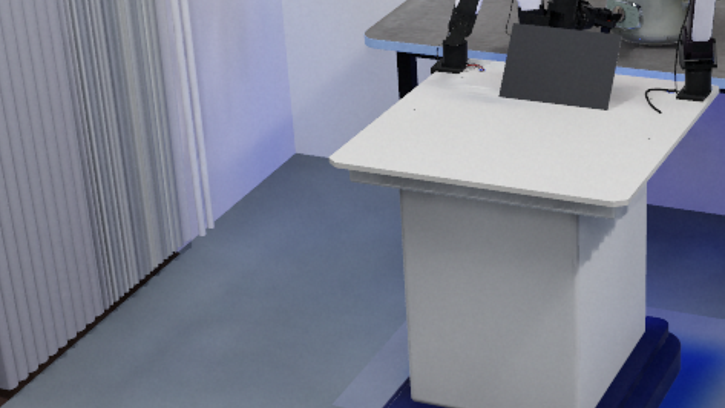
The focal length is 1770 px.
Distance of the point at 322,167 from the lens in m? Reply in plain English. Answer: The point at 322,167 lies at roughly 5.64 meters from the camera.
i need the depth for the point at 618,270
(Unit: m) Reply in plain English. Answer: Looking through the camera, the point at 618,270 is about 3.99 meters away.
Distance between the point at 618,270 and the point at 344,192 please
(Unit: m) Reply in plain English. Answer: The point at 618,270 and the point at 344,192 sit about 1.62 meters from each other.
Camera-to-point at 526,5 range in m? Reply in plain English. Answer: The picture puts the point at 526,5 at a depth of 4.18 meters.
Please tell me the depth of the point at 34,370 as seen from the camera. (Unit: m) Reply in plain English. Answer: The camera is separated from the point at 34,370 by 4.56 meters.
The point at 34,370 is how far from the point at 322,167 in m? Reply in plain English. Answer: The distance from the point at 322,167 to the point at 34,370 is 1.40 meters.
